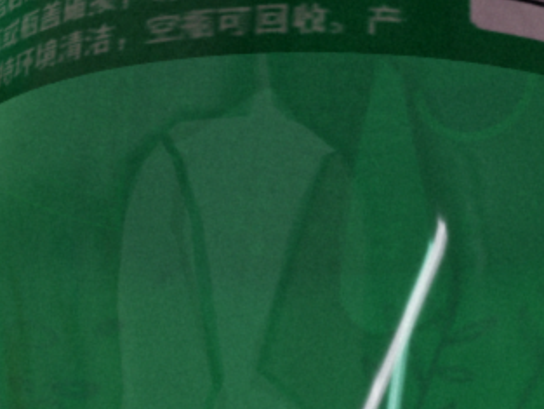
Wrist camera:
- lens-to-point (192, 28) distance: 70 mm
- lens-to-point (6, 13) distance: 81 mm
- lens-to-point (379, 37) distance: 68 mm
